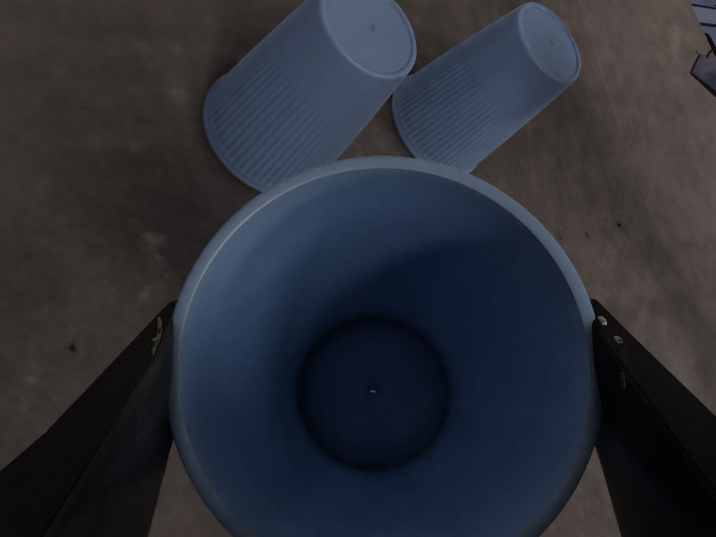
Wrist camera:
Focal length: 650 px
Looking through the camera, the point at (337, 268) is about 7 inches away.
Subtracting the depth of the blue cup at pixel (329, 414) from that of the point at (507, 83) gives 7 inches.
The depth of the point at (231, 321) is 6 inches.
